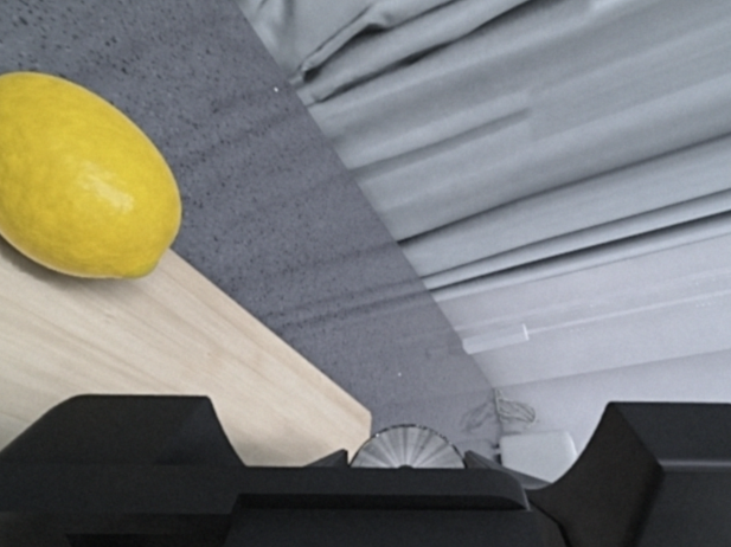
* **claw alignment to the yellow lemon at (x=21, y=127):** 14 centimetres left, then 12 centimetres up
